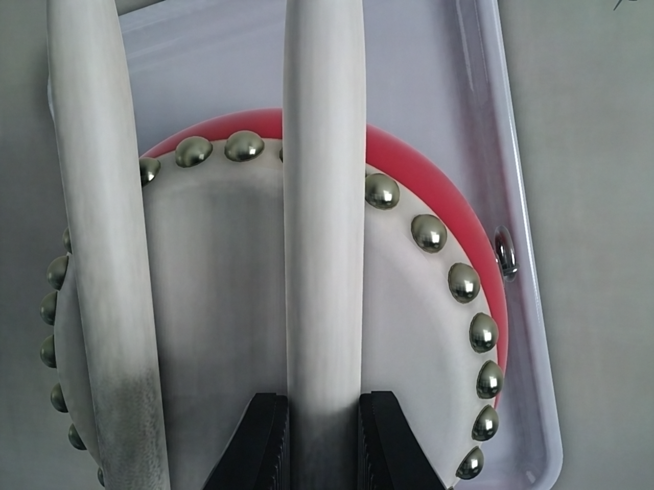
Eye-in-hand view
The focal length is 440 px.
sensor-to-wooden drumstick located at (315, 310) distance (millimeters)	76
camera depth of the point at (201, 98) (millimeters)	201
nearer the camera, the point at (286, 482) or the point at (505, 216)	point at (286, 482)
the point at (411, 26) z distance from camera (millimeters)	180
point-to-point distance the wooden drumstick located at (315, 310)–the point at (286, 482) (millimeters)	34
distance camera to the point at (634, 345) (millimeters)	199
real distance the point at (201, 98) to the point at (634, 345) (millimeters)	225
